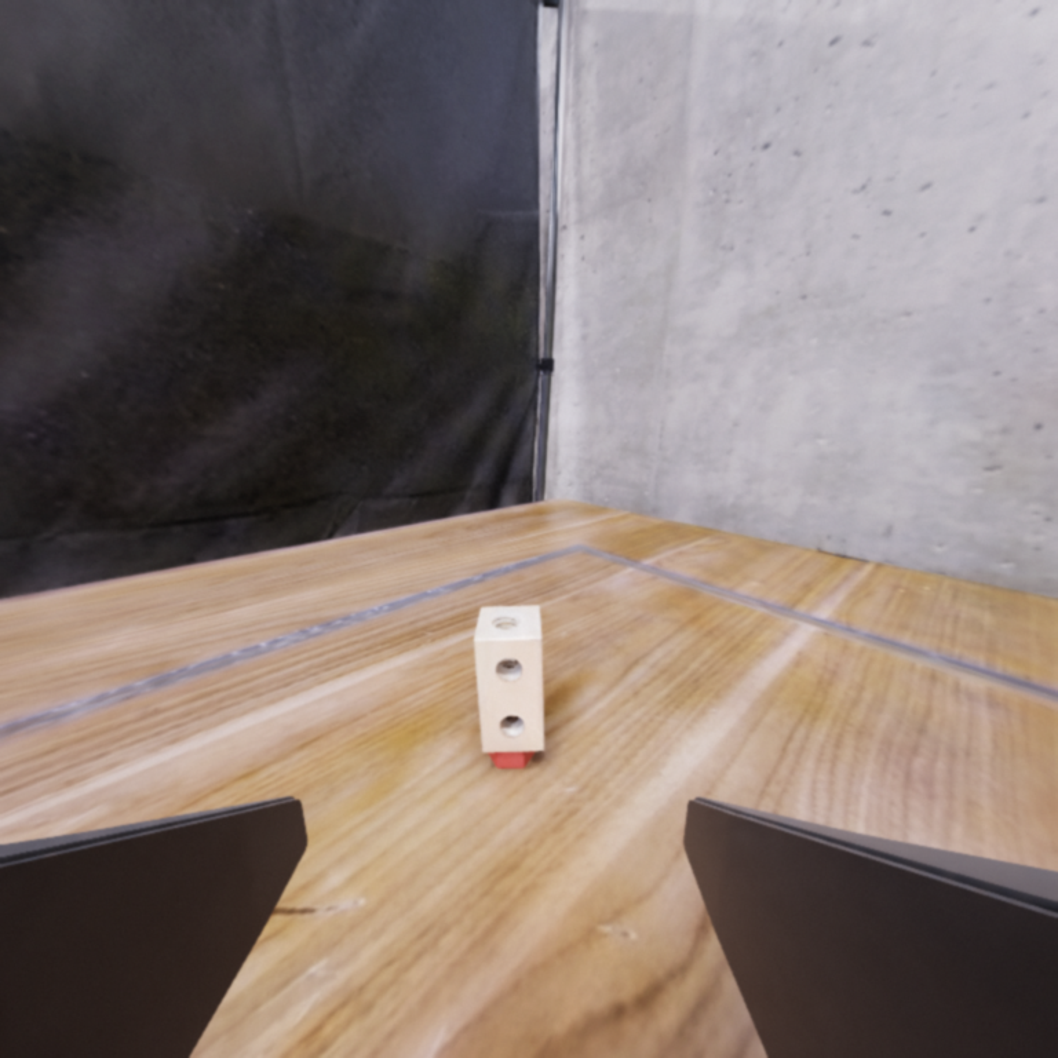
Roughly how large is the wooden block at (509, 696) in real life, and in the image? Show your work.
Physical size ≈ 6.7 cm
Edge pixels: (507, 606), (511, 752)
Size in pixels = √((511 - 507)² + (752 - 606)²) = 146 px
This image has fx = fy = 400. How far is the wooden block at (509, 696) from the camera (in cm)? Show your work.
Depth = focal length × physical size / size in pixels = 400 × 6.7 / 146 = 18.4 cm
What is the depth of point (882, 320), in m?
0.45
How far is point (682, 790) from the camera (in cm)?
18.5
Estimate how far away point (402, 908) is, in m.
0.14
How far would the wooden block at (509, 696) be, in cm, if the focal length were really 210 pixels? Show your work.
Depth = focal length × physical size / size in pixels = 210 × 6.7 / 146 = 9.6 cm
